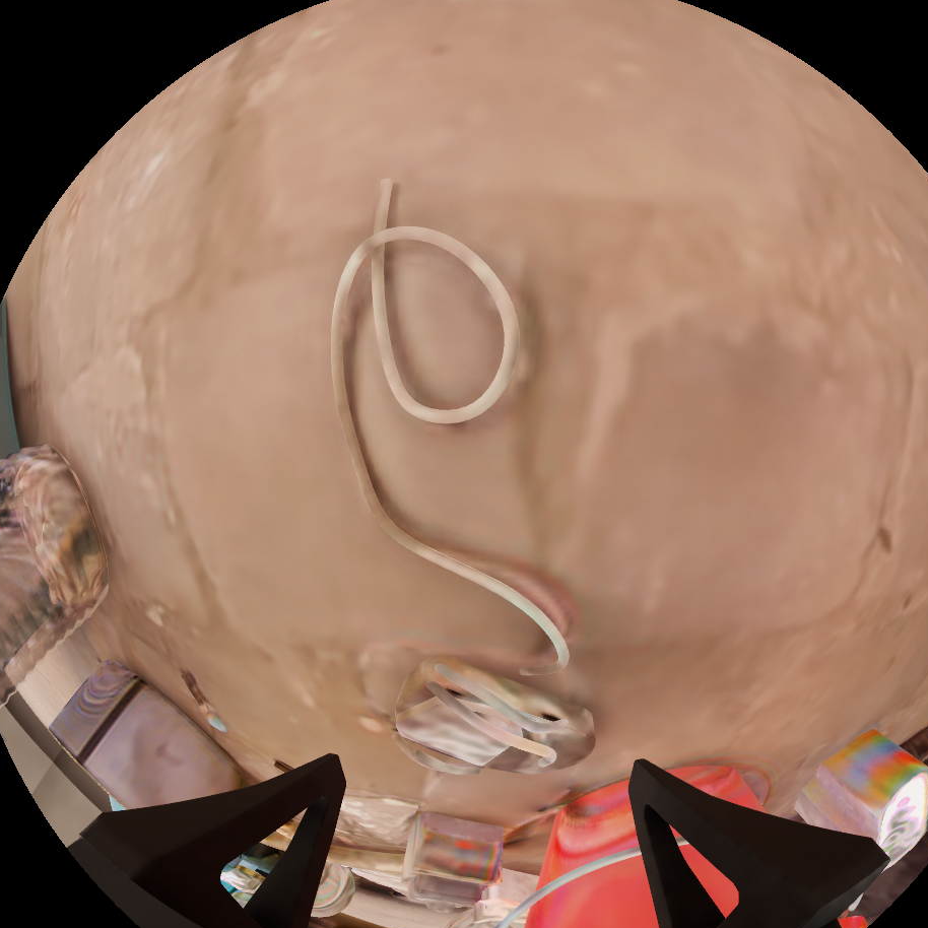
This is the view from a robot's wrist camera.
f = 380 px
Q: Tell me the end-effector-frame translation to the pot at x=169, y=761. Use inches. Number only. Count left and up and forward as positive.
A: (+8.0, -3.1, +1.3)
Q: Does the TCP fall short of the grey electrical box at x=432, y=871 after 3 inches along its heading?
A: no
Q: Left or right: where is the grey electrical box at x=432, y=871 relative to the jaws?
A: left
Q: Tell me how far into the scene the spot at x=725, y=797 sits, measured from the camera. Use inches. Number only.
A: 4.7
Q: In the gripper's own frame, where vertically is the grey electrical box at x=432, y=871 compared with the gripper's line of pointing? Use inches. Number only. Count up as positive.
A: -4.4
Q: Compared with the jaws, is the spot at x=450, y=745 on the left or the right?
A: left
